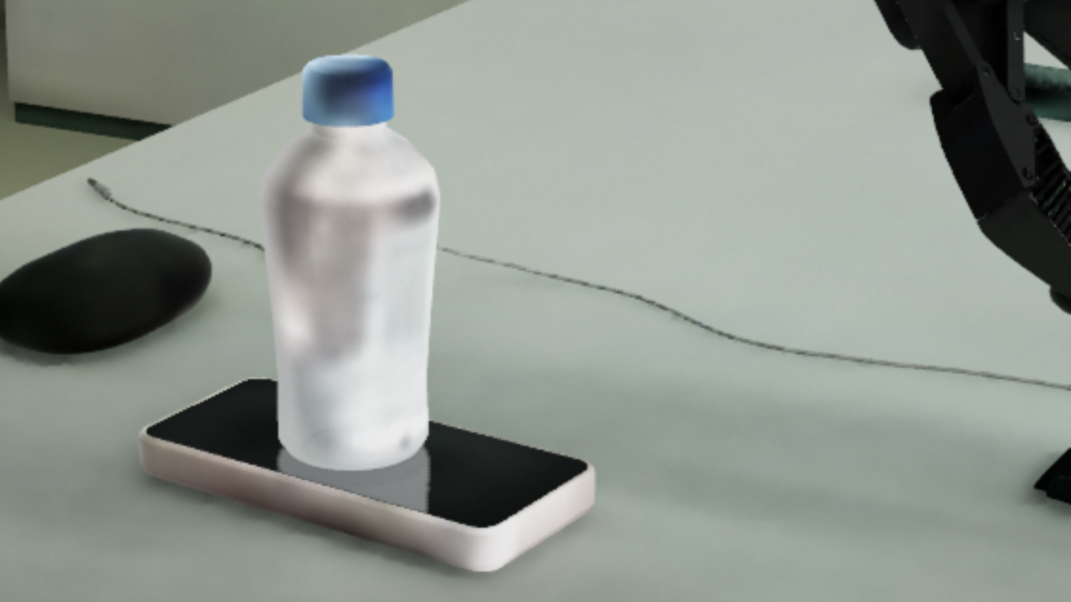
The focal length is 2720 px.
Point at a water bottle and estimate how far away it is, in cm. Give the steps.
Position in the image: (340, 374)
Edges: (348, 55), (348, 470)
Size in pixels = 470 − 55 = 415 px
True size ≈ 15.0 cm
Distance from the camera = focal length × true size / size in pixels = 2720 × 15.0 / 415 = 98.3 cm
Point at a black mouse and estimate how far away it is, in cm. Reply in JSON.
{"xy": [84, 317], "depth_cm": 114.1}
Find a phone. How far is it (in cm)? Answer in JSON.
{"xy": [496, 515], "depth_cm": 95.2}
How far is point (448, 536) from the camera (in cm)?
94.7
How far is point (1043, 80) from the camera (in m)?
1.505
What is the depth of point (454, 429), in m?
1.026
